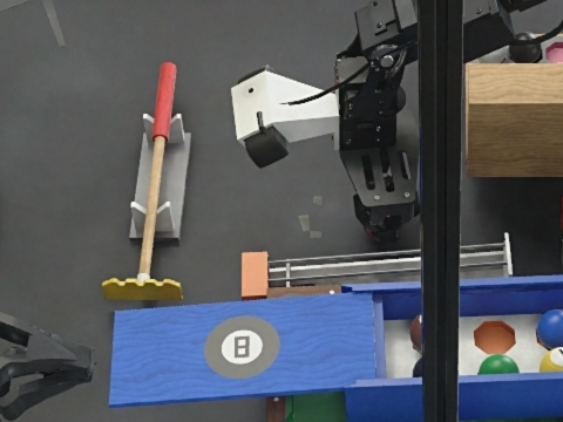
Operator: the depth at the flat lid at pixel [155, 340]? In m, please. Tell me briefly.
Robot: The distance from the camera to the flat lid at pixel [155, 340] is 1.34 meters.
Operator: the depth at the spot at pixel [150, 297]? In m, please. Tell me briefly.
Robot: The distance from the camera to the spot at pixel [150, 297] is 1.54 meters.
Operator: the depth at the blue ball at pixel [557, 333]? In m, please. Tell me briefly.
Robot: The distance from the camera to the blue ball at pixel [557, 333] is 1.33 meters.
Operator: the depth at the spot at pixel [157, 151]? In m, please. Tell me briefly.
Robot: The distance from the camera to the spot at pixel [157, 151] is 1.62 meters.
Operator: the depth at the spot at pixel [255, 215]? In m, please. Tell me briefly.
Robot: The distance from the camera to the spot at pixel [255, 215] is 1.62 meters.
